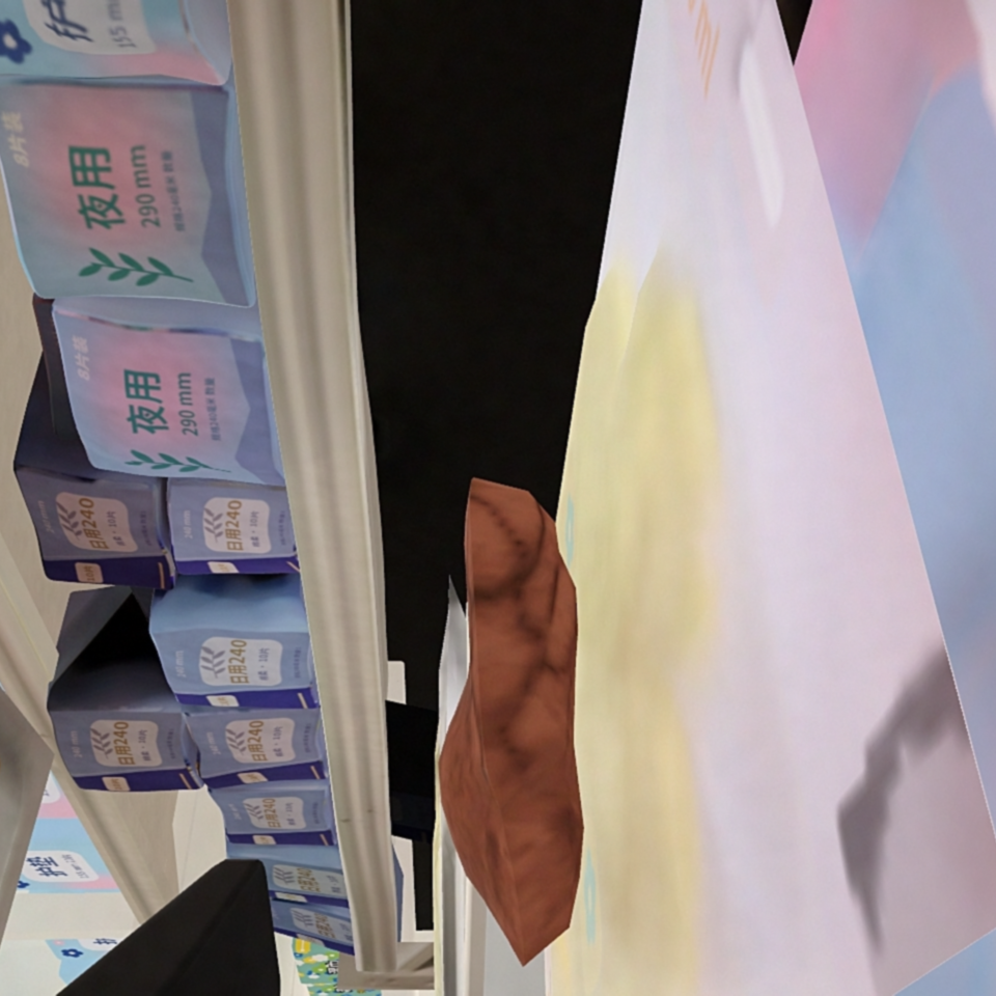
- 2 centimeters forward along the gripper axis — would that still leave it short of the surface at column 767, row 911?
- Yes
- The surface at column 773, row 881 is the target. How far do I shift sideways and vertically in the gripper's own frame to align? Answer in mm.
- The gripper should go 16 millimeters to the right and 27 millimeters down.
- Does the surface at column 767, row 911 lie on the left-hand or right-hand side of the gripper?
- Right, judging by the image.
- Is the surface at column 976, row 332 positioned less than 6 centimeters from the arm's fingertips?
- No
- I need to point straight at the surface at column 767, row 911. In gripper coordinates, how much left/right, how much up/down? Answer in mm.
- The sideways and vertical offset from the gripper's axis to the surface at column 767, row 911 is 16 millimeters to the right and 32 millimeters down.
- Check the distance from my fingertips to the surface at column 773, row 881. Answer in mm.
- My estimate: 46 millimeters.
